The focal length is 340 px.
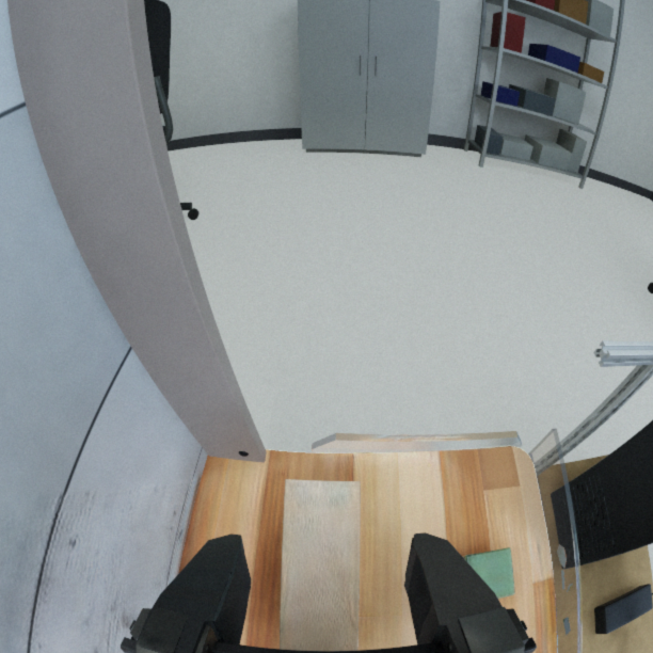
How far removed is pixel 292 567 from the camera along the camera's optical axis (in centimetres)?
10.1

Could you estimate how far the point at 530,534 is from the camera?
0.558 ft

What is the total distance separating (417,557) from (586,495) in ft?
1.804

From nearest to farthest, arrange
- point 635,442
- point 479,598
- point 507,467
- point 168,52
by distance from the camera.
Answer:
1. point 479,598
2. point 507,467
3. point 635,442
4. point 168,52

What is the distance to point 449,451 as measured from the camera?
220mm

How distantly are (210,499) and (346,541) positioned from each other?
0.130 metres

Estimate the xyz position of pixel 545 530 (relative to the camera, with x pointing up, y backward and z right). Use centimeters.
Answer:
(-14.3, -16.9, 15.3)

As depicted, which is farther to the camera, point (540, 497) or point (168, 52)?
point (168, 52)

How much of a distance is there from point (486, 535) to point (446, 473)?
0.176 feet

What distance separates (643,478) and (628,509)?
0.054 meters

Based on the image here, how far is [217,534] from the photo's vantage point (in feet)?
0.594

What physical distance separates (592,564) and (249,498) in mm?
673

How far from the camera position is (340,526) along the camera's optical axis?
0.110m

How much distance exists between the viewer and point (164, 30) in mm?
954

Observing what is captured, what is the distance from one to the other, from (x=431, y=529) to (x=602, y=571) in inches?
23.50

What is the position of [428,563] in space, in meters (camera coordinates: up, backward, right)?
(-0.067, -0.075, 0.029)

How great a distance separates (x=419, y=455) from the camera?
220 mm

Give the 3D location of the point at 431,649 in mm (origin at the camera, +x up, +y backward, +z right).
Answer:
(-76, -50, 24)

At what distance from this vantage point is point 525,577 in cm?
14.9

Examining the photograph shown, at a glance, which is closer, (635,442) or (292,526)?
(292,526)

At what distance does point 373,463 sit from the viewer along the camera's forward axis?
0.217m

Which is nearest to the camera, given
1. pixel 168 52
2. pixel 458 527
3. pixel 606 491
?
pixel 458 527

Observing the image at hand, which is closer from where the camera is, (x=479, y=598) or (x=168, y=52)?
(x=479, y=598)
